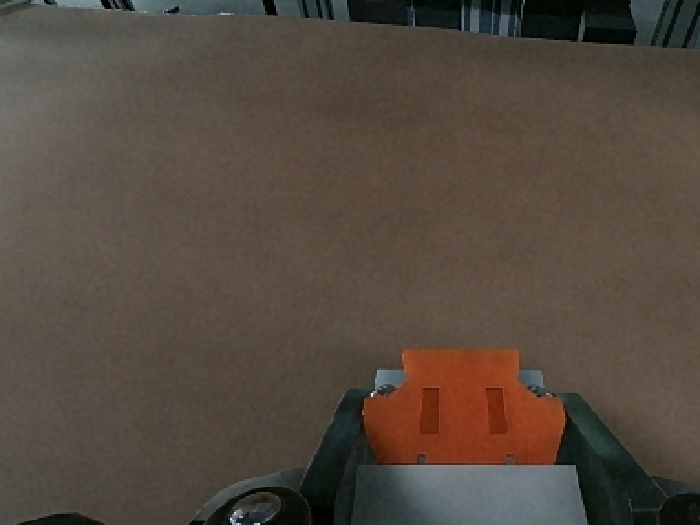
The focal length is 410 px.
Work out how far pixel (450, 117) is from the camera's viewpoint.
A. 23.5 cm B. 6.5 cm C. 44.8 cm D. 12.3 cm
A
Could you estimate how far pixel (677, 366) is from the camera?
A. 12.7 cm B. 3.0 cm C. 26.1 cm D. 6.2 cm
A
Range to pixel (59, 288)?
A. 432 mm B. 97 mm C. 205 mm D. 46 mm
C
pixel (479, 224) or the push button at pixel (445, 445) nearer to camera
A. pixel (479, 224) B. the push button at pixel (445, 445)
B
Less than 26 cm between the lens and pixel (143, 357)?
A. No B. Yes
B
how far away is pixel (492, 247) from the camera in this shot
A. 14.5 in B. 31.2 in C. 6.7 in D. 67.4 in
C
